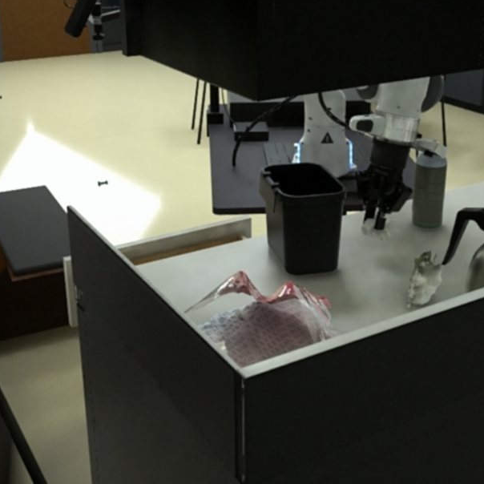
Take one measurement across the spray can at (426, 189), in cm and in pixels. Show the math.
Physical size ≈ 6.4 cm
Edge pixels: (413, 189), (444, 191)
Apparent size = √((444 - 413)² + (191 - 189)²) = 31 px
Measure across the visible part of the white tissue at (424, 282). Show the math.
Physical size ≈ 9.4 cm
Edge pixels: (421, 304), (430, 250)
Apparent size = √((430 - 421)² + (304 - 250)²) = 55 px
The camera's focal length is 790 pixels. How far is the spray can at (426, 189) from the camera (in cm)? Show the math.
Depth = focal length · physical size / apparent size = 790 · 6.4 / 31 = 163.1 cm
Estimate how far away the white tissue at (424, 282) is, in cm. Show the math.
Depth = focal length · physical size / apparent size = 790 · 9.4 / 55 = 135.0 cm
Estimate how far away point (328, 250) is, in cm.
146.9
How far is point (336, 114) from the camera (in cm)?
212.0
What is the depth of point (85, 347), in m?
1.46
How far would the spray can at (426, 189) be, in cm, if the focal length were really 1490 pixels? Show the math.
Depth = focal length · physical size / apparent size = 1490 · 6.4 / 31 = 307.6 cm
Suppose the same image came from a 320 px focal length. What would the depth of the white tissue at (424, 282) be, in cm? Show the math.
Depth = focal length · physical size / apparent size = 320 · 9.4 / 55 = 54.7 cm
